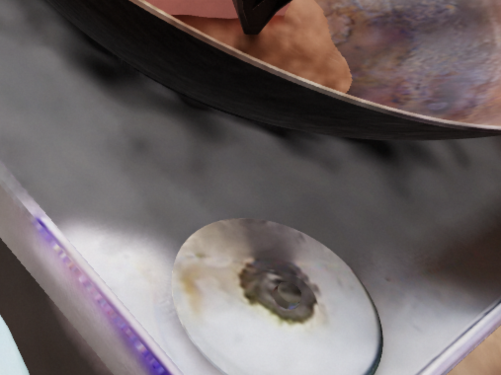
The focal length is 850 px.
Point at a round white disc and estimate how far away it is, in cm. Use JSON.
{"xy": [307, 332], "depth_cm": 39.6}
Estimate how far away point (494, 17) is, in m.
0.650
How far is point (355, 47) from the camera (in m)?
0.664
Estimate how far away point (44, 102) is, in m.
0.452
